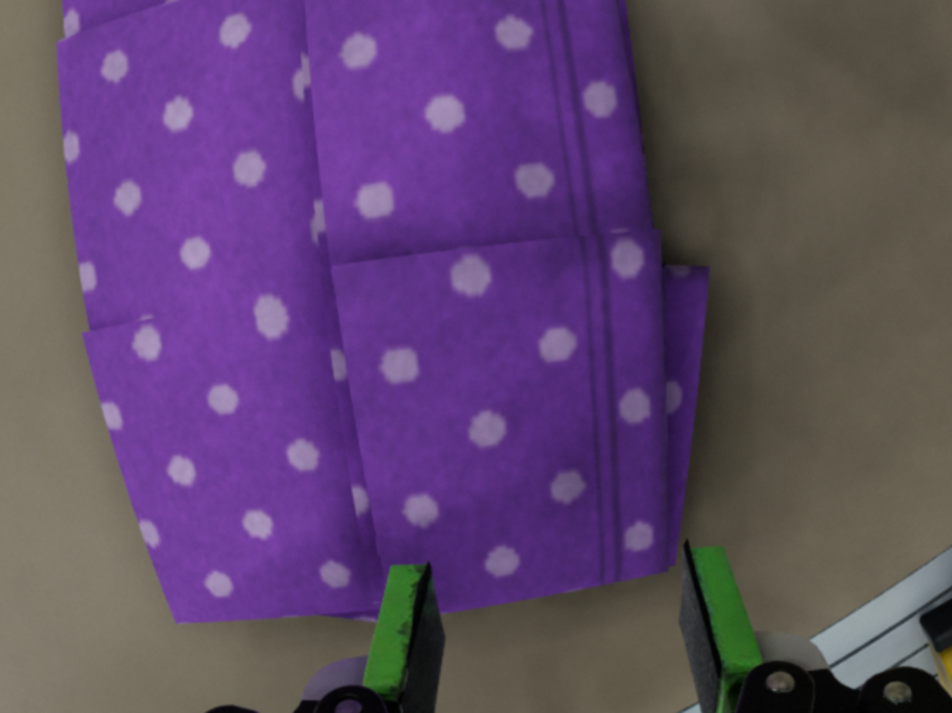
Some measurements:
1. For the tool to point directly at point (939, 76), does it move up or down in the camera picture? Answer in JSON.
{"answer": "up"}
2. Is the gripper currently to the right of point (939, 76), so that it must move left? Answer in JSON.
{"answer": false}
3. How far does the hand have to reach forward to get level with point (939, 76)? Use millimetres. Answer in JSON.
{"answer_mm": 72}
